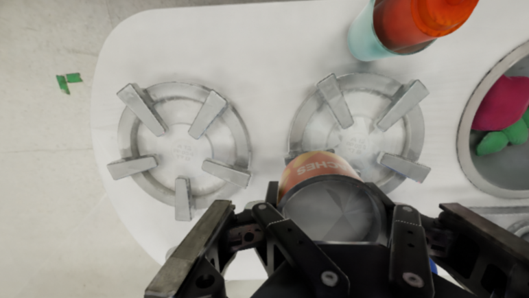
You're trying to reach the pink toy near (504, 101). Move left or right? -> right
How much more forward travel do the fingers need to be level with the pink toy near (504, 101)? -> 82 millimetres
